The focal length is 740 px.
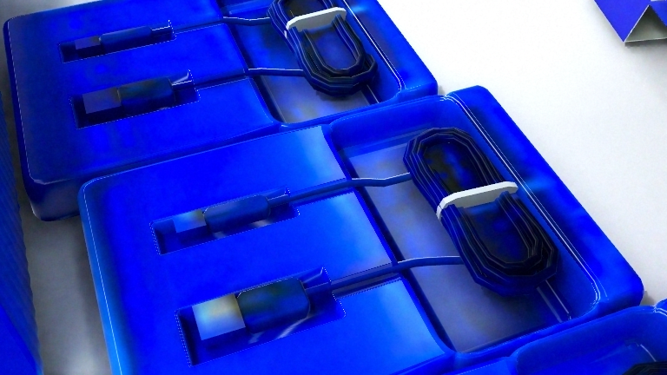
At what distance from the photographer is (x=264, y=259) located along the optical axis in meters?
0.214

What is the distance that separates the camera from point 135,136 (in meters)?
0.249

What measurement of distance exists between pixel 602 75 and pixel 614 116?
0.025 m

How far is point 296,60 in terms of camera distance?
0.292 meters

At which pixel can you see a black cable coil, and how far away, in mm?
(498, 220), 232 mm

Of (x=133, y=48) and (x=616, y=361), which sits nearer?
(x=616, y=361)

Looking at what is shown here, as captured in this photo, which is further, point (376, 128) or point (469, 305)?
point (376, 128)

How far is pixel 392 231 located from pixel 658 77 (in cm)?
13.9

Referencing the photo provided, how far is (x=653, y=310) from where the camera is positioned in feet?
0.675

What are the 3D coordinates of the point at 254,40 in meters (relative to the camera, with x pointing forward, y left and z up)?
(0.310, 0.033, 0.061)

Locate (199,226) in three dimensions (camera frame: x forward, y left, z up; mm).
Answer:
(223, 40, -12)

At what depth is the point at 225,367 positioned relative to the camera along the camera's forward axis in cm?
19.1

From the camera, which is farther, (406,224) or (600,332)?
(406,224)

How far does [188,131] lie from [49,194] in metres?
0.048

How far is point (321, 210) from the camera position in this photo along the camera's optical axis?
22.7 centimetres

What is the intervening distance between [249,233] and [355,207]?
0.033 metres

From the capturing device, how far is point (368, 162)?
10.32 inches

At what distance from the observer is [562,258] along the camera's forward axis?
0.723ft
